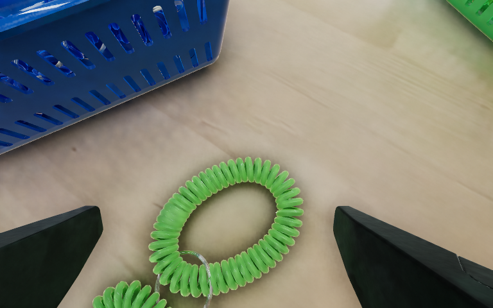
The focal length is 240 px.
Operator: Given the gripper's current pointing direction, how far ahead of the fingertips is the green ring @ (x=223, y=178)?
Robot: Approximately 15 mm.
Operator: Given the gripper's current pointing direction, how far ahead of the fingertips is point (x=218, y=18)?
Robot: Approximately 28 mm.
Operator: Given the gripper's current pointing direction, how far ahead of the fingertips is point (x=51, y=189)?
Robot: Approximately 23 mm.
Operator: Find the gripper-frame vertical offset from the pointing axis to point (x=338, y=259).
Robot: 20 mm down.
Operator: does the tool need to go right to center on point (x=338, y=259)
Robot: yes
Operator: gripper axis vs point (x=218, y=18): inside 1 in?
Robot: no
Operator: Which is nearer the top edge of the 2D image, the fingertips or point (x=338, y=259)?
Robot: The fingertips.
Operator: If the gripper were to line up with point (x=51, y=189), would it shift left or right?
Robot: Left.
